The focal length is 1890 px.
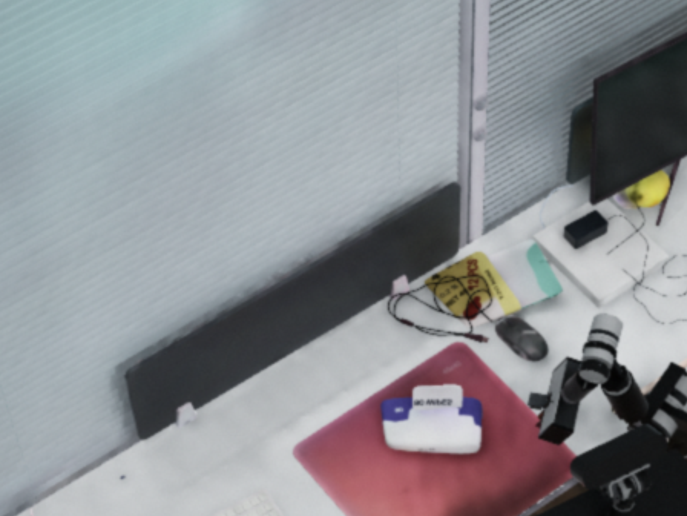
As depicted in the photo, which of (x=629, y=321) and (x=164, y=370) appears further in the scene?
(x=629, y=321)

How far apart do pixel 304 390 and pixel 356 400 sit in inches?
4.34

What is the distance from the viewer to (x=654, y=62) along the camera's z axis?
3.826 meters

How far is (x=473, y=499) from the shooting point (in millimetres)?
3720

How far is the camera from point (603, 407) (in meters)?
3.845

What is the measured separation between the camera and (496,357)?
3.933m

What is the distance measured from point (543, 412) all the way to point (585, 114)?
0.766 m

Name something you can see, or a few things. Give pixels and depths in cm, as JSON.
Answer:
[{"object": "pink desk mat", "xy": [442, 493], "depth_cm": 373.1}, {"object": "dark grey desk divider", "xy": [308, 304], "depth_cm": 385.6}, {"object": "snack bag", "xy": [494, 310], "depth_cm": 398.5}, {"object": "flat white box", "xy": [598, 280], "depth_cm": 401.0}]

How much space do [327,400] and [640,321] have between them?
0.683 meters

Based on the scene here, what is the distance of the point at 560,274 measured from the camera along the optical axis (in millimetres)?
4063

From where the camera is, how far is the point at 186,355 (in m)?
3.707

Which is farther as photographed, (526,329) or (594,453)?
(526,329)

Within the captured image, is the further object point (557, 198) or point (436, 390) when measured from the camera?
point (557, 198)

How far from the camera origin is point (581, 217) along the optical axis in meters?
4.076

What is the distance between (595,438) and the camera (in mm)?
3800

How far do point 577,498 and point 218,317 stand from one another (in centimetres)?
88.0

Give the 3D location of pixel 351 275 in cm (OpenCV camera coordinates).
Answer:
(1.7, 3.6, 388.3)

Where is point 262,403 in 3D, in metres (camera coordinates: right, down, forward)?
(-0.165, 0.297, 3.883)
